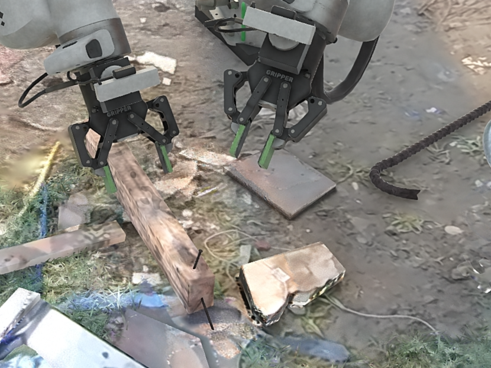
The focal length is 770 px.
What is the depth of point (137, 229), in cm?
110.6
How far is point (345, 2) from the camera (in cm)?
95.3
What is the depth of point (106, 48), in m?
0.996
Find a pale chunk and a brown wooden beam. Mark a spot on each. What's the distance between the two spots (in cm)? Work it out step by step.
Pale chunk: at (319, 267), depth ≈ 104.1 cm
Brown wooden beam: at (198, 295), depth ≈ 98.3 cm
Difference in the image plane ≈ 16.6 cm
Depth difference = 104.1 - 98.3 = 5.8 cm
Total distance = √(difference in the image plane² + depth difference²) = √(16.6² + 5.8²) = 17.6 cm
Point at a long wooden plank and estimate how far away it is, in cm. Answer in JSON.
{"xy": [4, 262], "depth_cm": 99.7}
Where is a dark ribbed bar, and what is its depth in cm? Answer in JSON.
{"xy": [390, 189], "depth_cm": 118.5}
